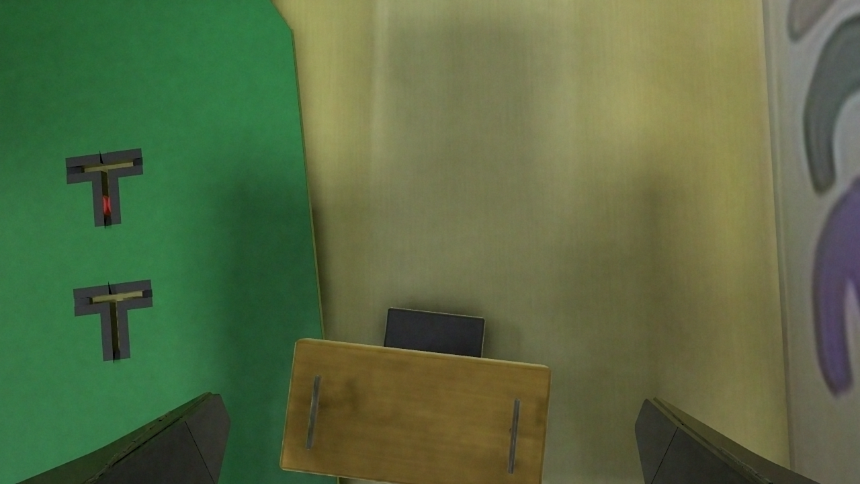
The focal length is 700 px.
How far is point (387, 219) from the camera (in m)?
0.229
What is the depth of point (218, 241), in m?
0.227
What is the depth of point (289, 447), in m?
0.160
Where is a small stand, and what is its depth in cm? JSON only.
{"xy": [392, 402], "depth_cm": 16.0}
